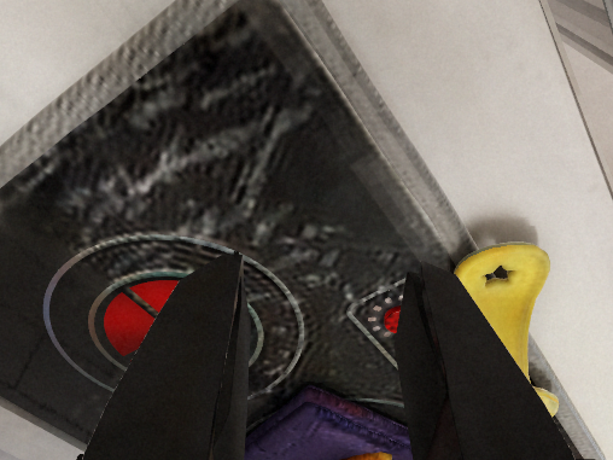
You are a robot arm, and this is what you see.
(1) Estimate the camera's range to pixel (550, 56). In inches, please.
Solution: 4.7 in or so.
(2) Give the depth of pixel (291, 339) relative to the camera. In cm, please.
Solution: About 17.6 cm.
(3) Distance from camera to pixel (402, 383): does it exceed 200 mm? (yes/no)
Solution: no
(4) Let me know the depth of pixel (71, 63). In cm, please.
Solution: About 11.7 cm from the camera.
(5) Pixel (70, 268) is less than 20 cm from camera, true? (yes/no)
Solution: yes
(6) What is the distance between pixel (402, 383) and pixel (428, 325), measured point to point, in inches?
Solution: They're about 0.9 in apart.
